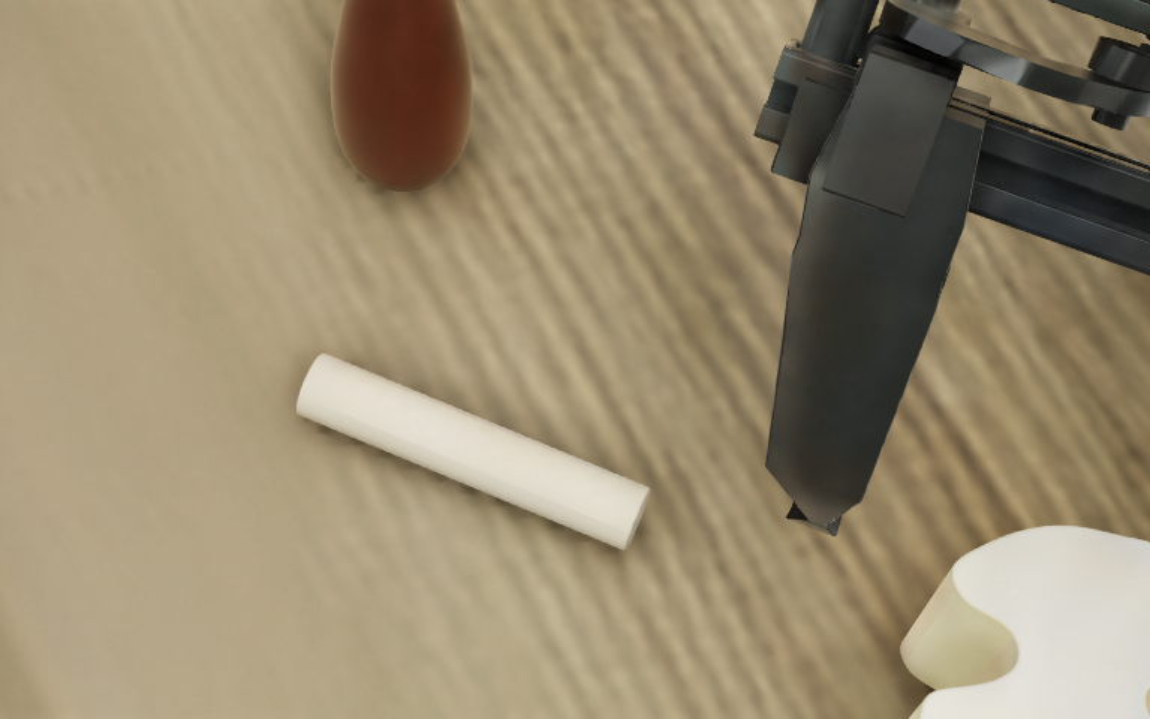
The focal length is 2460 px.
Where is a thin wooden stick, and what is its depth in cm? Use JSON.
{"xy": [430, 436], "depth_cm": 32.1}
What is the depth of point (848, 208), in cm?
25.8
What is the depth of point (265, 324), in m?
0.336
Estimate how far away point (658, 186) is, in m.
0.347
